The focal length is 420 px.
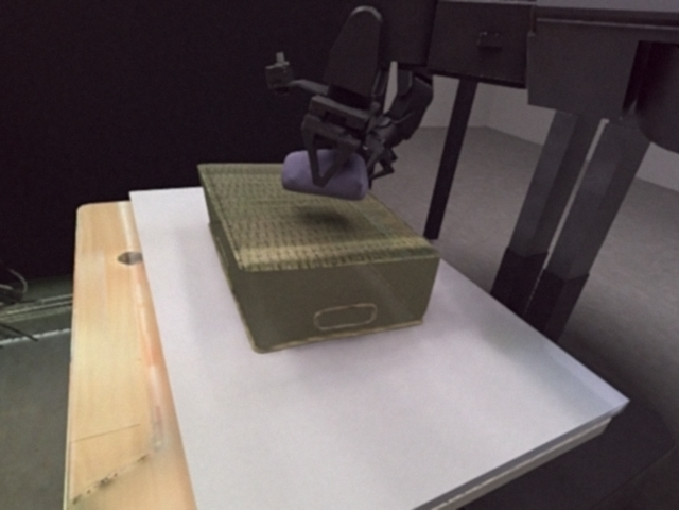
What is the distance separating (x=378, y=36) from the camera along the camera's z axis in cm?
42.7

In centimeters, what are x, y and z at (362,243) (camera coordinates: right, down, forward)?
(2.9, -1.4, 54.5)

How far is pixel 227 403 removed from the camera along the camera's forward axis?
44.6 cm

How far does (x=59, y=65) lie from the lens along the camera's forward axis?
4.186 feet

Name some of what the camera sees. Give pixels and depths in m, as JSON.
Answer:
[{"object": "purple folded cloth", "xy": [296, 174], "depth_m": 0.526}, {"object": "green woven basket", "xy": [333, 254], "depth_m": 0.509}]

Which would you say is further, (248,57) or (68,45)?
(248,57)

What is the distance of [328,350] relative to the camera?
53.7cm

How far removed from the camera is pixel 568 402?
1.662 feet

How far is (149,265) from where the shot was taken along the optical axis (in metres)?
0.659

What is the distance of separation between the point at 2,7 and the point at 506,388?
1.562m

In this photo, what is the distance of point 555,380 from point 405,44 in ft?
1.448

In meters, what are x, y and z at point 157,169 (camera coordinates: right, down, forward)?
(-0.691, -0.323, 1.567)

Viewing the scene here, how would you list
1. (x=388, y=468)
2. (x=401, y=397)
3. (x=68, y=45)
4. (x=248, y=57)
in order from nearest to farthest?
(x=388, y=468), (x=401, y=397), (x=68, y=45), (x=248, y=57)

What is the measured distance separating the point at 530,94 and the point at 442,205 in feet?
5.775

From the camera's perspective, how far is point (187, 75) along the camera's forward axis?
1467 millimetres

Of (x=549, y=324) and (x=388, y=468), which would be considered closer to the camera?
(x=388, y=468)

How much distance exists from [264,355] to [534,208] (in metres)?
0.618

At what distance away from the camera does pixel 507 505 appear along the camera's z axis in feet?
2.531
